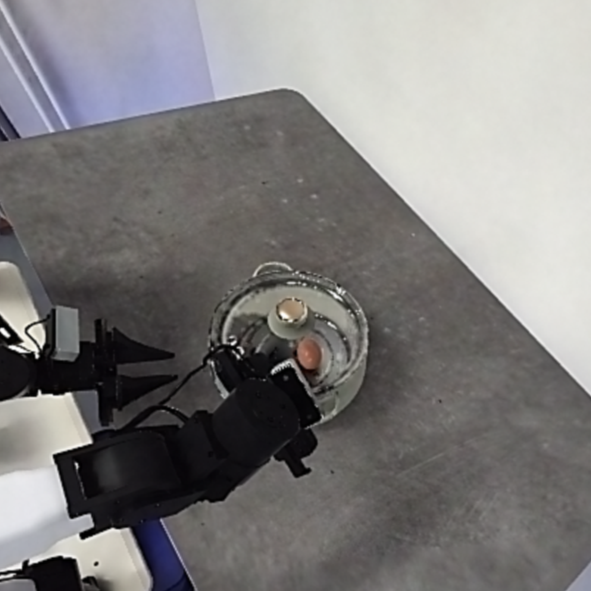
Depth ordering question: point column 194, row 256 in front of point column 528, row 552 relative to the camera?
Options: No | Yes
No
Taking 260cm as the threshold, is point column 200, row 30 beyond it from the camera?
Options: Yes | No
No
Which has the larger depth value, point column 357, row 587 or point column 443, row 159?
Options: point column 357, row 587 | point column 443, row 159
point column 443, row 159
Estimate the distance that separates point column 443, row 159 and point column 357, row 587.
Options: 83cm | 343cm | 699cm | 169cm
83cm
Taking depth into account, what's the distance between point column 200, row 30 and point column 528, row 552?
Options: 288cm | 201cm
201cm
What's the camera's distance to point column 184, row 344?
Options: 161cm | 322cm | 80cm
80cm
